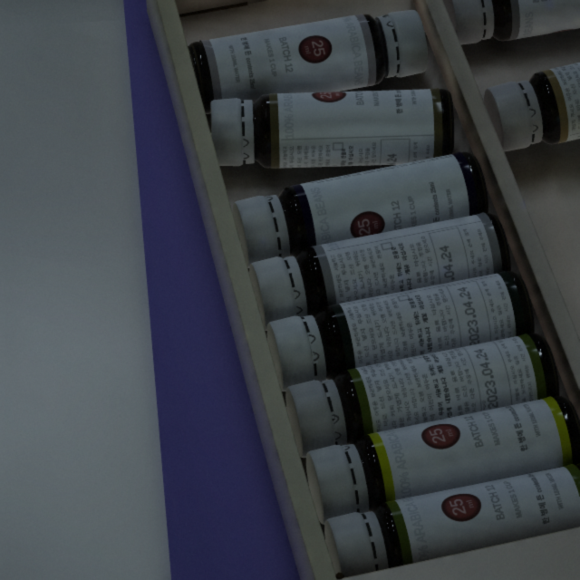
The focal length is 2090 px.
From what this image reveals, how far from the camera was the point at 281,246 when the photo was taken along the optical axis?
64.8 cm

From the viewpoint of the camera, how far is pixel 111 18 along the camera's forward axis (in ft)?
2.405

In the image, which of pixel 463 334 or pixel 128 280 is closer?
pixel 463 334

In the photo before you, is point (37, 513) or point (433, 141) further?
point (433, 141)

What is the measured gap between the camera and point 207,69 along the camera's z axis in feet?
2.243

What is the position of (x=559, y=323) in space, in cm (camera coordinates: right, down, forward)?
(8.0, 1.0, 61.9)

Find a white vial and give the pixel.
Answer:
(293, 131)

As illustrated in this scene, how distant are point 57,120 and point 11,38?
4.3cm

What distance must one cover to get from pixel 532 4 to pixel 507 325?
13.4 cm

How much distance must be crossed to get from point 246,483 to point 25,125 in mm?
161

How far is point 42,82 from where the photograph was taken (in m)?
0.715

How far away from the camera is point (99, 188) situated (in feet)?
2.250

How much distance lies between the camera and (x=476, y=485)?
0.590m

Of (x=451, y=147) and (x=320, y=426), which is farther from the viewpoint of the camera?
(x=451, y=147)

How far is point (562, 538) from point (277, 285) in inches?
4.70

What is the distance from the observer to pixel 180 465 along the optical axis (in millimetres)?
619

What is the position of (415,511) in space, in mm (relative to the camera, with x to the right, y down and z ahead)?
(35, 61, 580)

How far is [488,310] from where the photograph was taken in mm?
624
